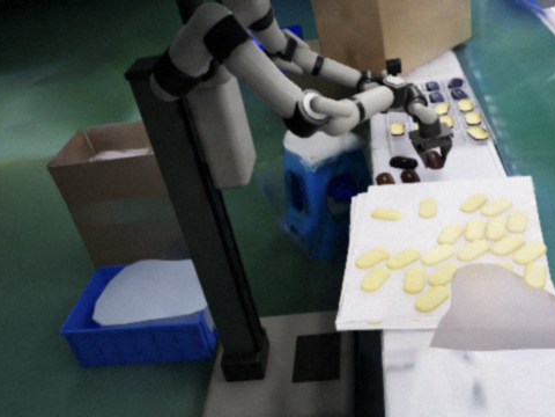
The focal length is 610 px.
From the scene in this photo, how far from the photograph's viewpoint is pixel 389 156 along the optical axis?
1767mm

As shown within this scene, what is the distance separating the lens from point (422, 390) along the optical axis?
104.5 centimetres

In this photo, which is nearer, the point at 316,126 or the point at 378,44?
the point at 316,126

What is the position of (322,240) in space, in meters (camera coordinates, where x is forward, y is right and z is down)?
(2.673, 0.196, 0.140)

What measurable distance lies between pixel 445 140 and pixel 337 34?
3.017 feet

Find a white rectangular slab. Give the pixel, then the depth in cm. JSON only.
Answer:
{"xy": [392, 306], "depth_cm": 119.6}

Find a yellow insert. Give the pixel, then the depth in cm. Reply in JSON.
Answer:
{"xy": [412, 282], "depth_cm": 122.7}

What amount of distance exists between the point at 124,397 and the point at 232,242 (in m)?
0.884

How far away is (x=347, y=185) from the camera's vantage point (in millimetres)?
3025

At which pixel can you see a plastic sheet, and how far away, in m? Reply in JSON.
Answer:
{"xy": [528, 314], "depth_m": 1.090}

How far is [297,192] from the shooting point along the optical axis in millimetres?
2953

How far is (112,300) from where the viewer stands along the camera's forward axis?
95.87 inches

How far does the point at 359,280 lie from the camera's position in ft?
4.212

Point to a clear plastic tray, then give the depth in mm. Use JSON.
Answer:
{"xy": [459, 134], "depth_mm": 1791}

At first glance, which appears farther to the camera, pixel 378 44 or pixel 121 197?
pixel 121 197

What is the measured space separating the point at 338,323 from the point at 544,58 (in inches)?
58.66

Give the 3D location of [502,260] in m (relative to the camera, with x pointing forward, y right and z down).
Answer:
(1.241, 0.467, 0.107)

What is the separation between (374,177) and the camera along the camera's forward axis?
168.8 cm

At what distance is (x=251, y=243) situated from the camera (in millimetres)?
2945

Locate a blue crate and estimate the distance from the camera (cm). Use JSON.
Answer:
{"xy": [117, 351], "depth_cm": 237.0}

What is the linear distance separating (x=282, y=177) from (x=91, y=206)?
1131 mm

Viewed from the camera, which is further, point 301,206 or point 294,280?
point 301,206
